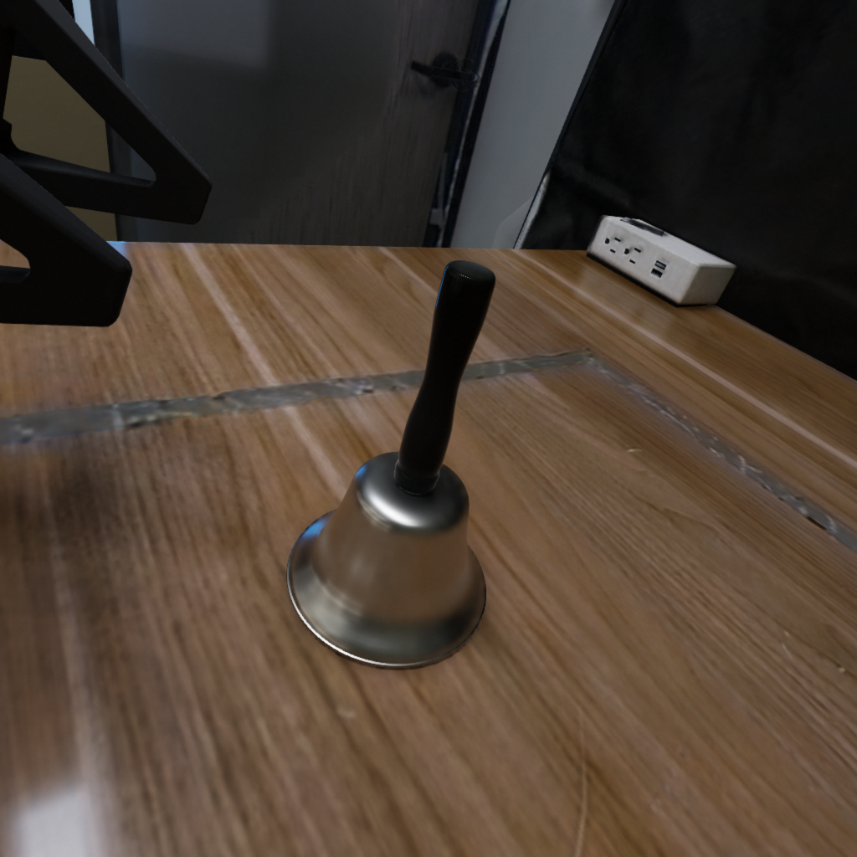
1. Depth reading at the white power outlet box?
59 cm
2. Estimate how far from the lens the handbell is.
18 cm
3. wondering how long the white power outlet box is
15 cm
